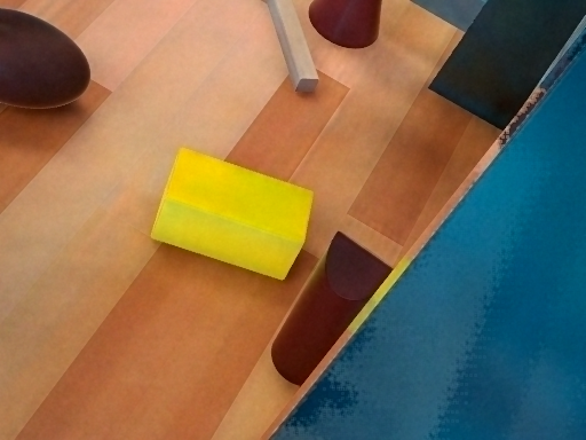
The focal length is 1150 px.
Query: distance from camera to the yellow rectangular block @ (218, 227)? Report lengths in centimetres.
Result: approx. 46.7 cm
Query: Does the thin light wooden stick @ (300, 57) fall at a range of less than 40 cm from the camera? True or false?
Result: false
Query: What's the depth to the spot at pixel (105, 187)? Report lengths in centimetres.
Result: approx. 49.0 cm
Query: What distance is the spot at pixel (171, 432) from the camera at? Report lengths in centimetres.
Result: approx. 43.0 cm
Query: Please identify which of the spot at pixel (116, 55) and the spot at pixel (261, 229) is nearest the camera.
Result: the spot at pixel (261, 229)
